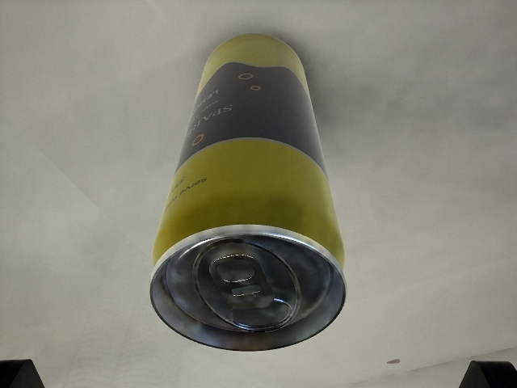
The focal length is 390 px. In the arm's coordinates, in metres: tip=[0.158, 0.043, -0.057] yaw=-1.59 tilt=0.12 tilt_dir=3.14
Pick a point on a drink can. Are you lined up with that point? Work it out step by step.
Drink can: pixel (258, 137)
Going straight down, the gripper lands at: (250, 281)
Error right in the image ≈ 0.003 m
Error up in the image ≈ 0.022 m
Image right, in the arm's axes = (cos(yaw), sin(yaw)) = (cos(-1.59), sin(-1.59)) = (-0.019, -1.000)
Image up, in the arm's axes = (-sin(yaw), cos(yaw)) = (1.000, -0.019)
Move = error right * image right + error up * image up = 0.003 * (-0.019, -1.000) + 0.022 * (1.000, -0.019) = (0.022, -0.003) m
New position = tip + move = (0.158, 0.043) + (0.022, -0.003) = (0.180, 0.040) m
Length of the move = sqrt(0.022^2 + (-0.003)^2) = 0.022 m
Lined up (within 0.02 m)? 0.022 >= 0.02, so no
